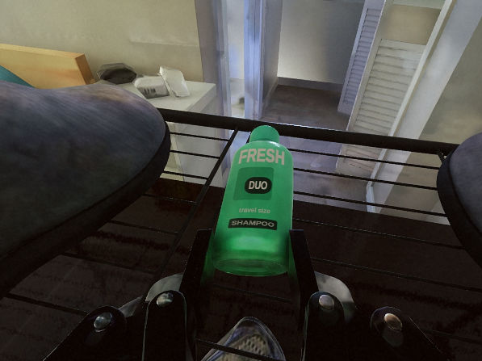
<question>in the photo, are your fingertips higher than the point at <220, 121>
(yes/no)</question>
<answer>No.</answer>
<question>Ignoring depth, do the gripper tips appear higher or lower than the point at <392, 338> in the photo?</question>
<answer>Higher.</answer>
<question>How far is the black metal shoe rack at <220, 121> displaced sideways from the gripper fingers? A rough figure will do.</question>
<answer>Left 0.04 m.</answer>
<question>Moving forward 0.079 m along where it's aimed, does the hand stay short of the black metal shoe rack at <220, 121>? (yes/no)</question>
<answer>Yes.</answer>
